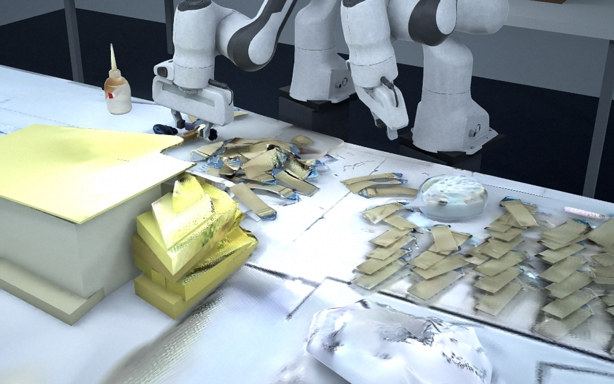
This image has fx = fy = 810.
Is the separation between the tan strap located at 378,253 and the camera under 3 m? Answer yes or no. Yes
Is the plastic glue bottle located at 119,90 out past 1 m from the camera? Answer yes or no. Yes
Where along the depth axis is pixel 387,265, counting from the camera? 1.46 m
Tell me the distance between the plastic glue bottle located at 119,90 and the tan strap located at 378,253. 0.93 m
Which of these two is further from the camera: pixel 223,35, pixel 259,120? Pixel 259,120
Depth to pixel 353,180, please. 1.77 m
